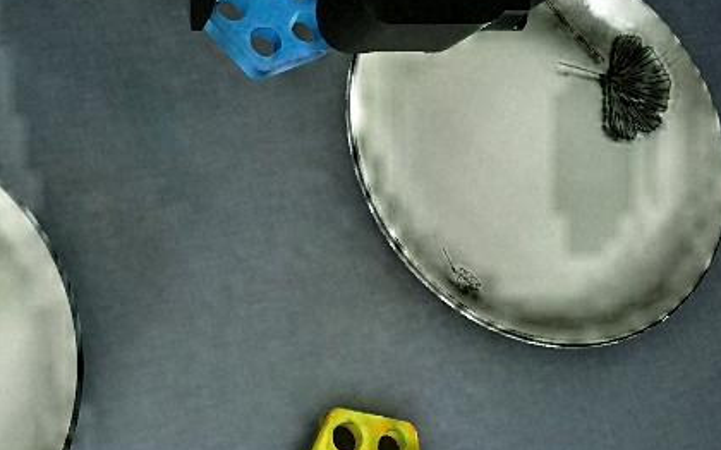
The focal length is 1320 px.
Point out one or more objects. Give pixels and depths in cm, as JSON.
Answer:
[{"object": "white plate", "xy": [507, 143], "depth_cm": 57.0}]

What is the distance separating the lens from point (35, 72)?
1.662 feet

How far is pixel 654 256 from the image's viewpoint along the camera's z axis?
571mm

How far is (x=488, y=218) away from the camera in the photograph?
55.5cm

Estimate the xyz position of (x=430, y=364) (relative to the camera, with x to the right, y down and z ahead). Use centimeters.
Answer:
(2.8, 5.6, 53.3)

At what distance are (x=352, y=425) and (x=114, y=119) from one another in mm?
150

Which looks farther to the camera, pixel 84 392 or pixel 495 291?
pixel 495 291

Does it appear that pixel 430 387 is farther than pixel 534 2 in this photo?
Yes

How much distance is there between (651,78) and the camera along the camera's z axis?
1.958ft

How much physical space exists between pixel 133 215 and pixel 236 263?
1.74 inches

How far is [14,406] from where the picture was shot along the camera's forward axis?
45.3 centimetres

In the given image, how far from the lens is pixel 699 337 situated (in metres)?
0.585

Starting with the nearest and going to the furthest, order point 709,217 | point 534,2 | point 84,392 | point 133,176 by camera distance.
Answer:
1. point 534,2
2. point 84,392
3. point 133,176
4. point 709,217

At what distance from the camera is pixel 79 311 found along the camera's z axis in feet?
1.594

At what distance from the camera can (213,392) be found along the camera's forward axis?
1.627 feet

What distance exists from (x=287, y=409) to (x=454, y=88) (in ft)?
0.521

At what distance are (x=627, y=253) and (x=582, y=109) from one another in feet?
0.223

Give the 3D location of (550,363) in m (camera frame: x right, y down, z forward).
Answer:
(0.079, 0.057, 0.554)
